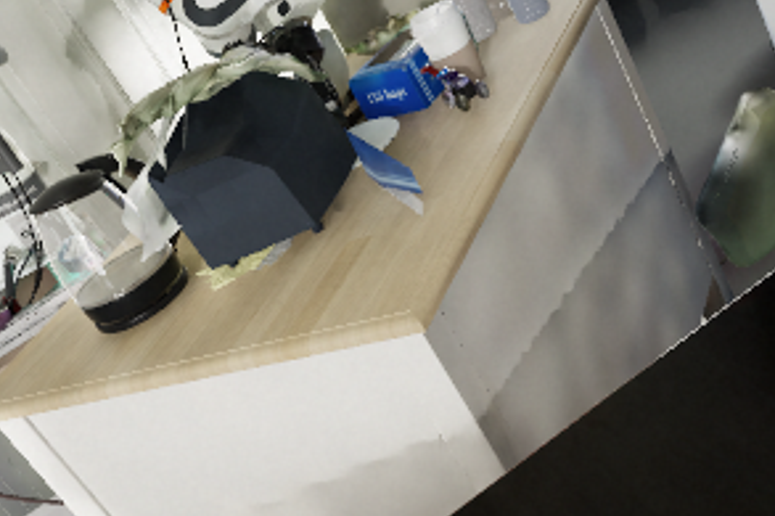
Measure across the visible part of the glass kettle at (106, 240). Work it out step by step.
Physical span ≈ 20.7 cm
Opposite edges: (58, 182), (155, 300)
Apparent span = √((155 - 58)² + (300 - 182)²) = 153 px
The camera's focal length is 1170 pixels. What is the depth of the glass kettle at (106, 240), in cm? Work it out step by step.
Distance = focal length · physical span / apparent span = 1170 · 20.7 / 153 = 158.3 cm
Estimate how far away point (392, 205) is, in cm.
162.0
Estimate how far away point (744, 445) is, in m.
1.09
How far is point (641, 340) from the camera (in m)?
1.97
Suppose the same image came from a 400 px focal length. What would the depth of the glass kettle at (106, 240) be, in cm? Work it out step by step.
Distance = focal length · physical span / apparent span = 400 · 20.7 / 153 = 54.1 cm
